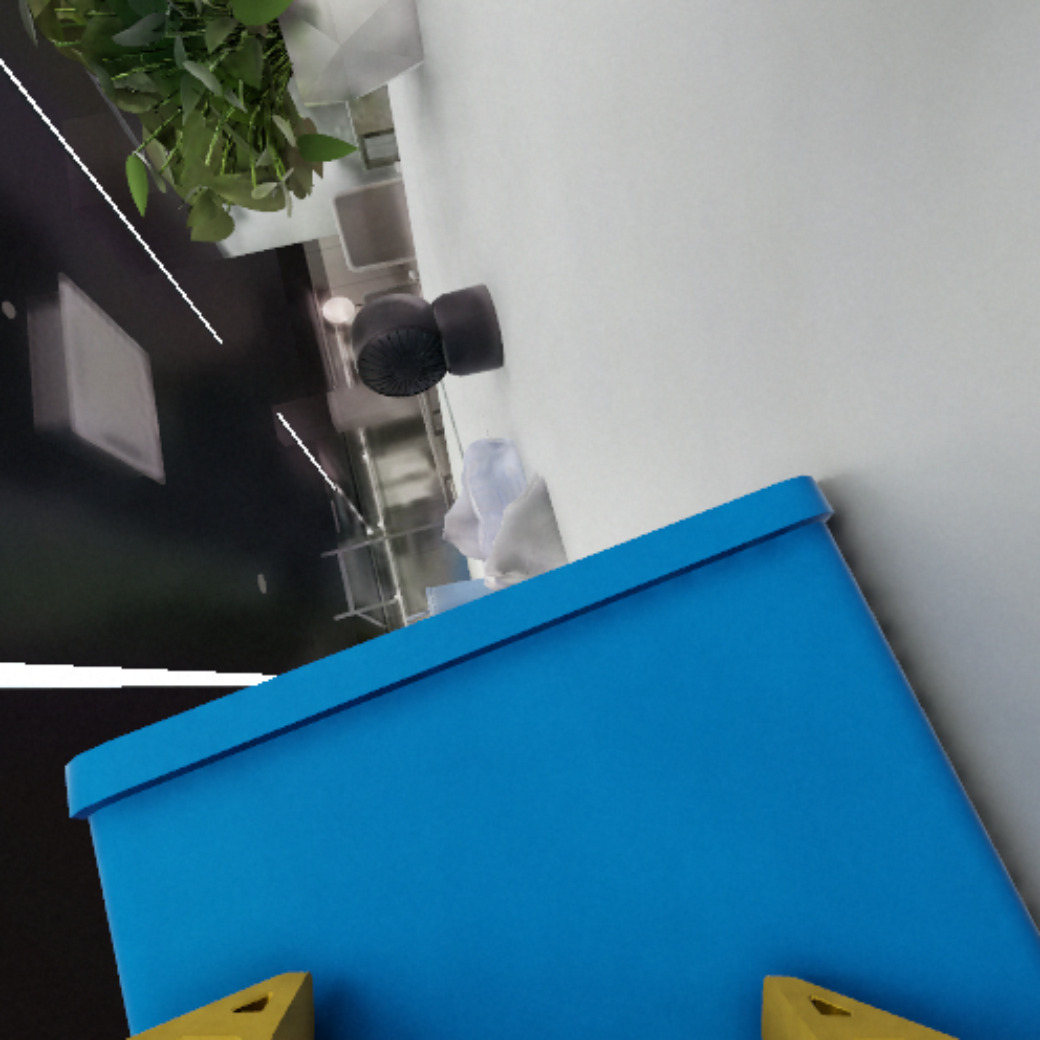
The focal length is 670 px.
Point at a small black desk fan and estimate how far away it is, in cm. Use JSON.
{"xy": [412, 340], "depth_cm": 59.6}
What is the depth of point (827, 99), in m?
0.130
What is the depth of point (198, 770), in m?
0.132
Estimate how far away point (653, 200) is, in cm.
21.8
